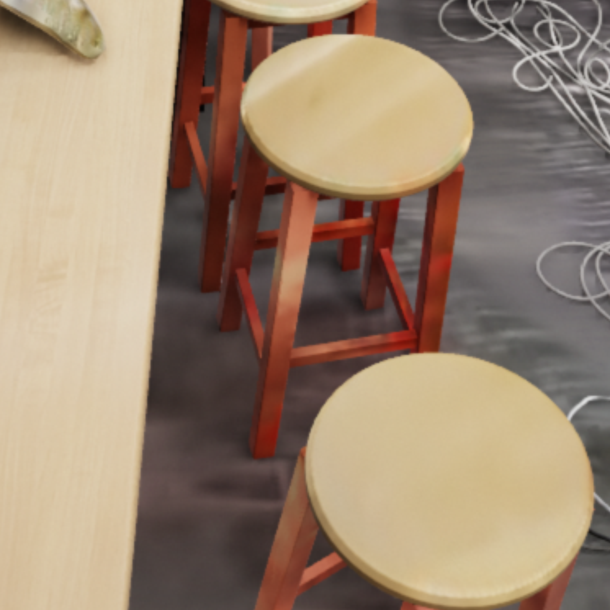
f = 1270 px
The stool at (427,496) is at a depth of 1.42 meters.
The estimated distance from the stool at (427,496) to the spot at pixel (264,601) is 0.44 meters.
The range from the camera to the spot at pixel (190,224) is 2.50 meters.
